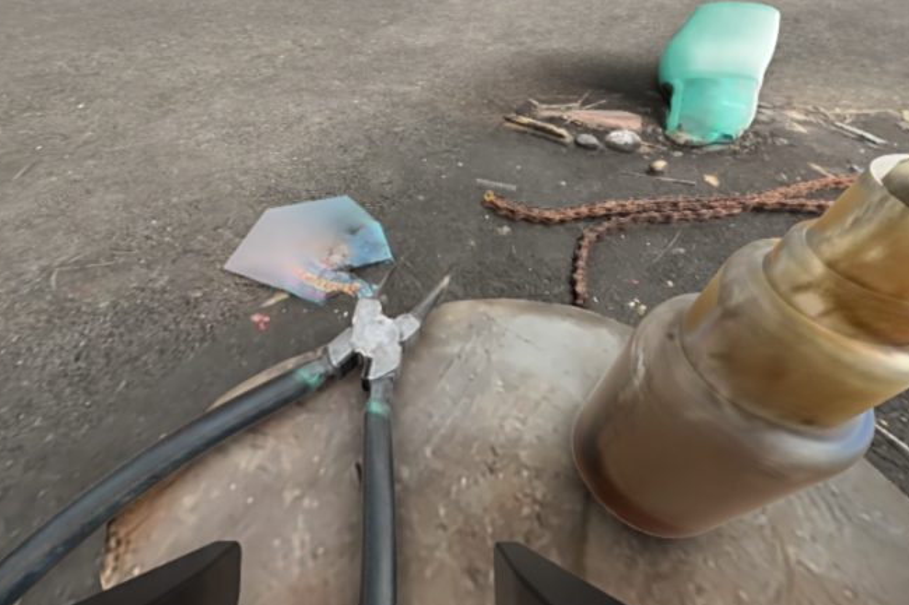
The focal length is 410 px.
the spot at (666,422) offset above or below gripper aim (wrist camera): 2.4 centimeters up
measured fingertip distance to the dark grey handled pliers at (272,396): 6.7 centimeters
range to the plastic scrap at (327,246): 25.5 centimeters
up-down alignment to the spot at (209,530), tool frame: 1.2 centimeters down
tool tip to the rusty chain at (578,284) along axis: 18.4 centimeters
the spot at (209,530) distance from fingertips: 6.3 centimeters
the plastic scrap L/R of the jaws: left
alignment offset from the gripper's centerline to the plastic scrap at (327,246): 4.1 centimeters left / 9.1 centimeters up
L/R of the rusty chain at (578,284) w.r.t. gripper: right
